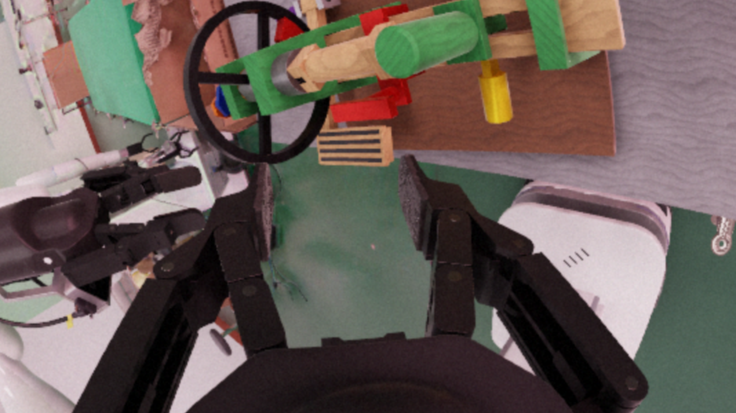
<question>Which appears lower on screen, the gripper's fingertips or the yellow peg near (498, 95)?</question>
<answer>the gripper's fingertips</answer>
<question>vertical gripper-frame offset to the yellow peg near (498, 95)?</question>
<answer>up: 2.2cm</answer>
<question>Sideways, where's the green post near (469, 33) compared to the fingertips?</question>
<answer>right: 6.5cm</answer>
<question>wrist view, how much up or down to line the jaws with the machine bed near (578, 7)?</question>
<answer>up: 8.0cm</answer>
